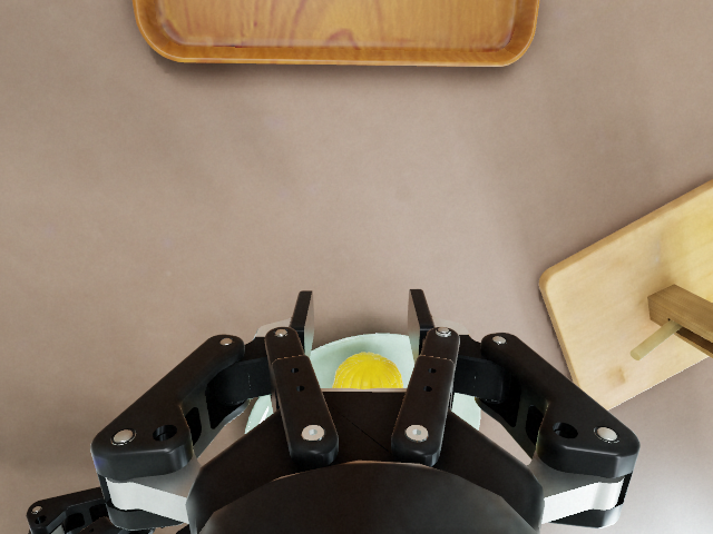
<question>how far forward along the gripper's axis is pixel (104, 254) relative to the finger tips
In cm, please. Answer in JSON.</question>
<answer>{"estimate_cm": 7.4}</answer>
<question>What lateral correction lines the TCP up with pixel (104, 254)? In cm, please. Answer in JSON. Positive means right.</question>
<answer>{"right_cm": -15.8}</answer>
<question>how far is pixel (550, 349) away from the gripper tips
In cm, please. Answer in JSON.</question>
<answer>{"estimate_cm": 23.3}</answer>
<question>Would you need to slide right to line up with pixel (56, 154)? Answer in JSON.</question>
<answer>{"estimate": false}</answer>
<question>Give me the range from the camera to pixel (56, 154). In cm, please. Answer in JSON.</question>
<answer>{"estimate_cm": 25.4}</answer>
